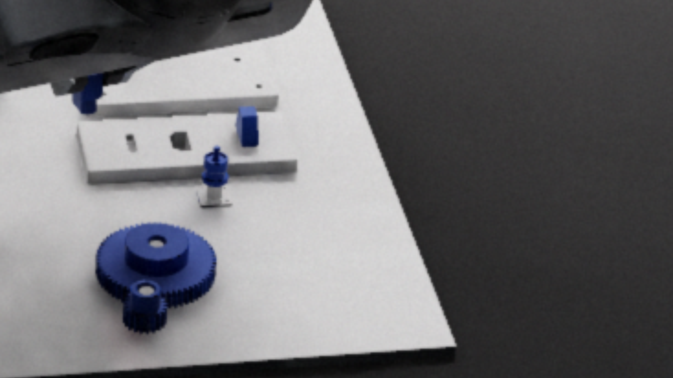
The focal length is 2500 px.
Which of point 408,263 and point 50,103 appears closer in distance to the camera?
point 408,263

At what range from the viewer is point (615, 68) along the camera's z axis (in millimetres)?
1512

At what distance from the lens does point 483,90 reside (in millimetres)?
1480

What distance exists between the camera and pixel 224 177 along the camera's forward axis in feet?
4.423

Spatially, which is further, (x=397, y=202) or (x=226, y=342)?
(x=397, y=202)

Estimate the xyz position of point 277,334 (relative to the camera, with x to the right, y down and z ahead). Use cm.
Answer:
(-3.0, 7.4, 126.5)

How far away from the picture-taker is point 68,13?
115.5cm

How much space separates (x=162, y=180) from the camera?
1368 mm

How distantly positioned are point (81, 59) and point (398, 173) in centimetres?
23.9

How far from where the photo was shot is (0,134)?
1392mm

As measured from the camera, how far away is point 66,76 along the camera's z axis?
1248mm

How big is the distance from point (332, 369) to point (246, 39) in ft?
0.582

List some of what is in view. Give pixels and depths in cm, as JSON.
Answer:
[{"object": "small blue gear", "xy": [149, 320], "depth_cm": 125.2}, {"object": "large blue round gear", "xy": [116, 261], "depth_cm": 128.8}, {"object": "small blue block", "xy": [252, 120], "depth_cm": 138.2}]

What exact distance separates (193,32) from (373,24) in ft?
1.216

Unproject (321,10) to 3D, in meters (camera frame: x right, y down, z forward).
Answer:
(-0.009, -0.109, 1.530)

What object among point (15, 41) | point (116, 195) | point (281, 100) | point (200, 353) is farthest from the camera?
point (281, 100)

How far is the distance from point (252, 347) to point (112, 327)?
0.234 feet

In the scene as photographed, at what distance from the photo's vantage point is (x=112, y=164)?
136.3cm
